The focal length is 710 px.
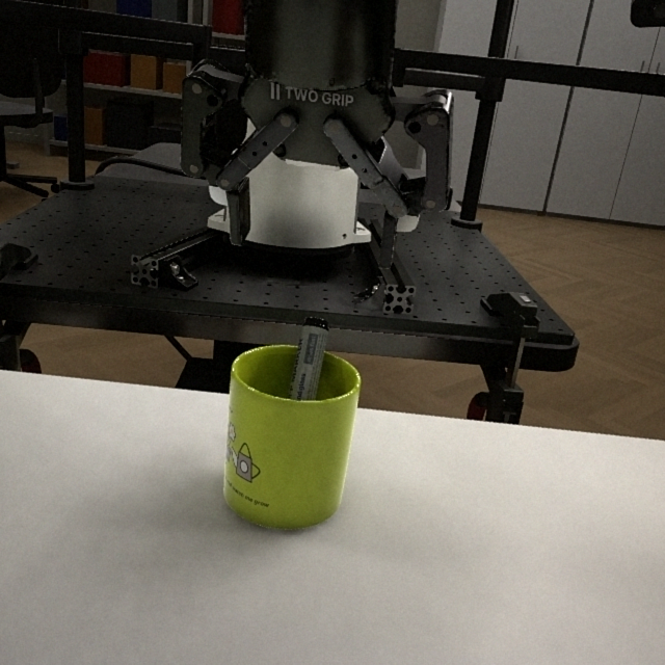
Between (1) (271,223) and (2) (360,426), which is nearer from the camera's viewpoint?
(2) (360,426)

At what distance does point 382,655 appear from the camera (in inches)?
14.77

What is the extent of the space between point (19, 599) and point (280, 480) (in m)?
0.158

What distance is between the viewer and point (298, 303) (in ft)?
2.340

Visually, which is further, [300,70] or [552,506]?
[552,506]

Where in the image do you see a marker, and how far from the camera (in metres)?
(310,381), 0.476 metres

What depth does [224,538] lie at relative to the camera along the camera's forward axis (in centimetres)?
44.7

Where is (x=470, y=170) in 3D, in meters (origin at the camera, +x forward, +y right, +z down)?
(1.126, 0.218, -0.256)

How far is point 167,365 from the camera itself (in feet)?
7.452

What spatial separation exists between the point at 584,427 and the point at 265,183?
1732mm

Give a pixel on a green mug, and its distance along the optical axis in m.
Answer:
[288, 466], 0.441 m

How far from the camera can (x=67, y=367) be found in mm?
2183

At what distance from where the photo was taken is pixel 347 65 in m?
0.330

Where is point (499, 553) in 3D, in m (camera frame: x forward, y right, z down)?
(0.465, 0.109, 0.144)

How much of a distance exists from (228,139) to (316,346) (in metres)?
1.019

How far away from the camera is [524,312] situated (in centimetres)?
66.7

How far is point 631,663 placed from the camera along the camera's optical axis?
39.0 centimetres

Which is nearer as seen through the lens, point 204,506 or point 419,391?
point 204,506

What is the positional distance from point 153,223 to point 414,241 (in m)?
0.363
